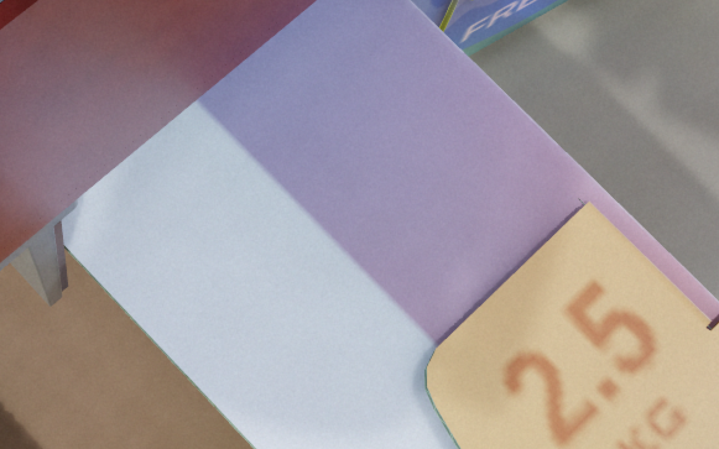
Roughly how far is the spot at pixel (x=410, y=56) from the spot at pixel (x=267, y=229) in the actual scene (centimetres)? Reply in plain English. The distance of the spot at pixel (x=410, y=56) from the spot at pixel (x=267, y=229) is about 4.9 cm.
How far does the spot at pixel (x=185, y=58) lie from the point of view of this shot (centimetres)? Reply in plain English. In this image, the depth of the spot at pixel (x=185, y=58) is roughly 19.2 cm.
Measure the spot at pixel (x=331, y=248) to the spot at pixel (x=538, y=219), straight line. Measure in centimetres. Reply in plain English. The segment joining the spot at pixel (x=331, y=248) and the spot at pixel (x=538, y=219) has a length of 4.3 cm.
